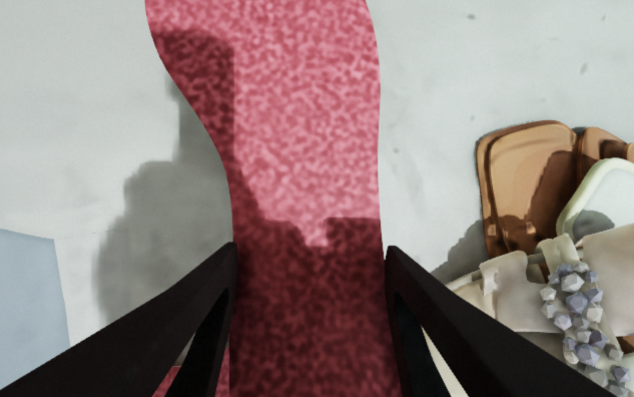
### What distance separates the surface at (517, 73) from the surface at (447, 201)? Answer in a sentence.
They're about 0.11 metres apart.

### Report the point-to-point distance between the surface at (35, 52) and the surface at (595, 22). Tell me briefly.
About 0.41 metres, straight-line.

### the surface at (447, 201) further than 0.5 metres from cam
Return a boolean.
False

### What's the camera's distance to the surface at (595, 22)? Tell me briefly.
Maybe 0.23 metres.

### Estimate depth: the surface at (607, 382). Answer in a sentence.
The surface at (607, 382) sits about 0.14 metres away.

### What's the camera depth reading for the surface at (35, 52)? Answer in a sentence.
That's 0.20 metres.

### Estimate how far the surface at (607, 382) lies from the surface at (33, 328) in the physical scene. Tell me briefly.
Around 0.32 metres, point to point.

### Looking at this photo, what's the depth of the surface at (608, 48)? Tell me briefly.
Depth: 0.23 metres.

